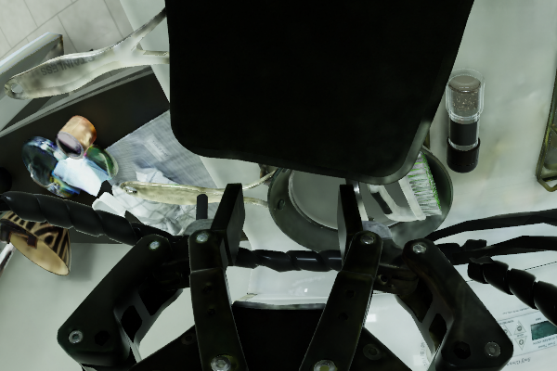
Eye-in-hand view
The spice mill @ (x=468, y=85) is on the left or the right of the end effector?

right

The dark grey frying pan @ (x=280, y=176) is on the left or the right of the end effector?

left

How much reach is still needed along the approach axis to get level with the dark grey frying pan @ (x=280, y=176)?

17.3cm

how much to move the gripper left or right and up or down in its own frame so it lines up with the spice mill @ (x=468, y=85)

right 16.8cm, then up 1.7cm

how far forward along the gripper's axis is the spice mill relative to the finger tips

15.6cm

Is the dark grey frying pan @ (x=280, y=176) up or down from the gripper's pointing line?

down

